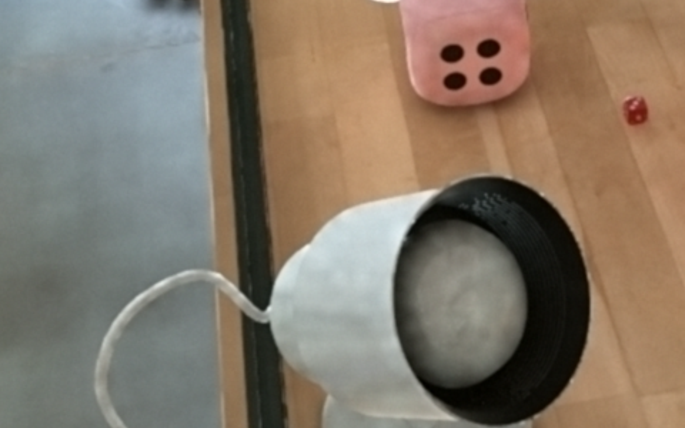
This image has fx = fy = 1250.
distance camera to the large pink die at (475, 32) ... 0.804 meters.
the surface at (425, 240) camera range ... 0.563 meters.
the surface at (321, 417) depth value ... 0.701 meters.
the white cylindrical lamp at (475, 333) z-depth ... 0.558 meters.
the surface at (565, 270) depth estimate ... 0.586 meters.
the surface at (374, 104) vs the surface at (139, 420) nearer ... The surface at (374, 104).
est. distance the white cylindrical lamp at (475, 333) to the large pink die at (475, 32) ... 0.301 meters.
